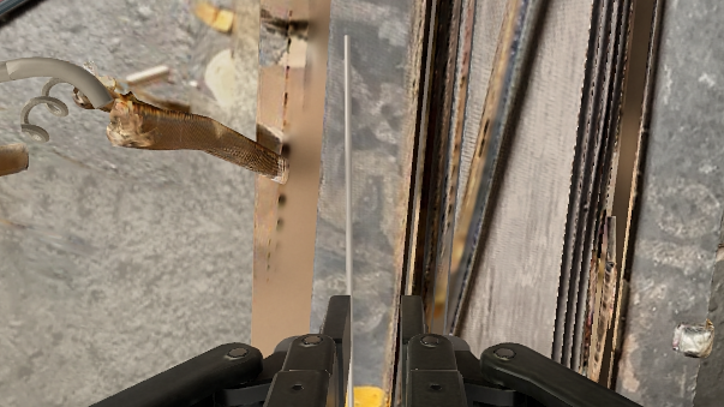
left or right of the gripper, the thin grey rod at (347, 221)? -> Left.
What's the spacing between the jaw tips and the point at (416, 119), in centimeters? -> 10 cm.
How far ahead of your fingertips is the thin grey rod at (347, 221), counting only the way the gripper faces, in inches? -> 2 in.
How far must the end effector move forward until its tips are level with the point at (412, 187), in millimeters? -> 64 mm.
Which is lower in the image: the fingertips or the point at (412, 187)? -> The fingertips.
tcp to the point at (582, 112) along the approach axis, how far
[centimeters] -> 5 cm.
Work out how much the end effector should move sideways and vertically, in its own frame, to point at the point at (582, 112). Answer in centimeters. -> Right by 9 cm / up by 7 cm.
